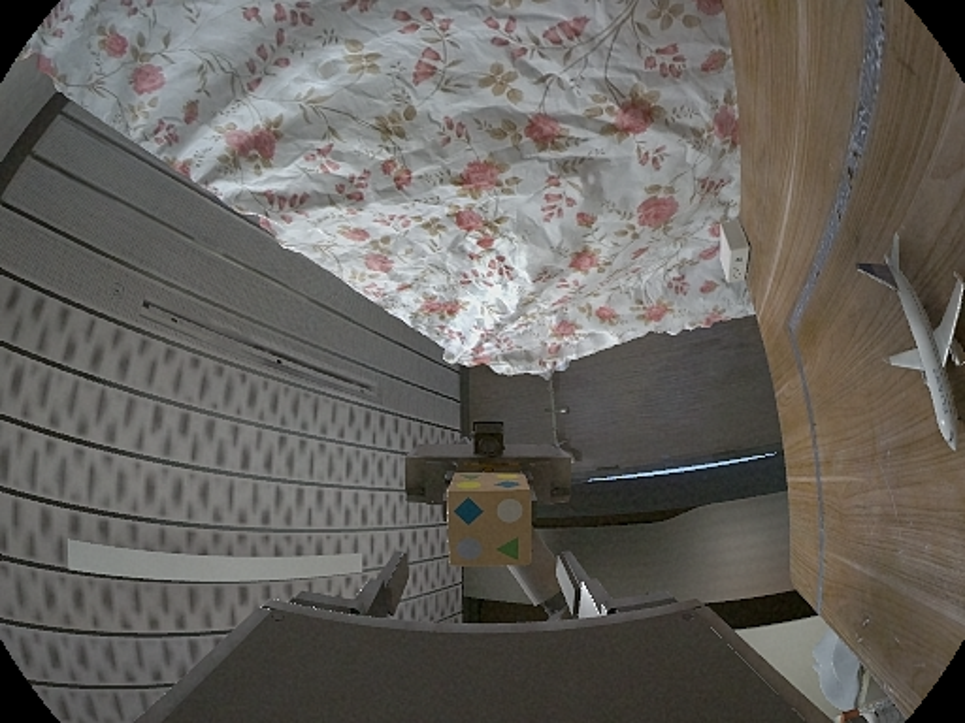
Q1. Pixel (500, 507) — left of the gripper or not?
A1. No.

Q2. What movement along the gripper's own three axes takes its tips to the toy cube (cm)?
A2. Right: 0.9 centimetres, then up: 2.2 centimetres, then forward: 2.6 centimetres.

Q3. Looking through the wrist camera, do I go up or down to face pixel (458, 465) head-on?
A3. Up.

